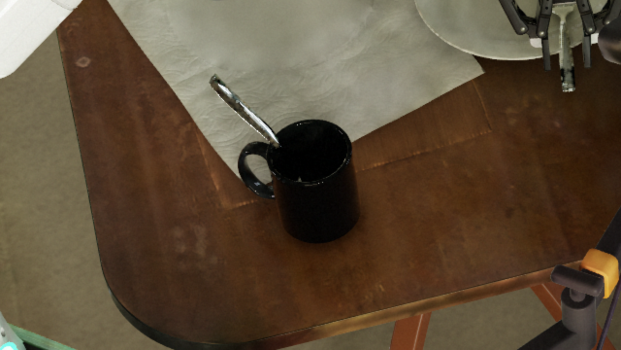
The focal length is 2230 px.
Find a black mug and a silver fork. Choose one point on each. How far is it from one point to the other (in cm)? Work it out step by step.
Black mug: pixel (318, 139), depth ≈ 217.1 cm
Silver fork: pixel (570, 68), depth ≈ 224.2 cm
Difference across the image ≈ 26.3 cm
Depth difference = 224.2 − 217.1 = 7.1 cm
Distance = √(difference across the image² + depth difference²) = √(26.3² + 7.1²) = 27.2 cm
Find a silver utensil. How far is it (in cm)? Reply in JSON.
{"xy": [250, 120], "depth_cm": 212.7}
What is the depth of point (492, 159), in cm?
221.6
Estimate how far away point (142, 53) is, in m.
2.379
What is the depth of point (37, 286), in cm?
319.7
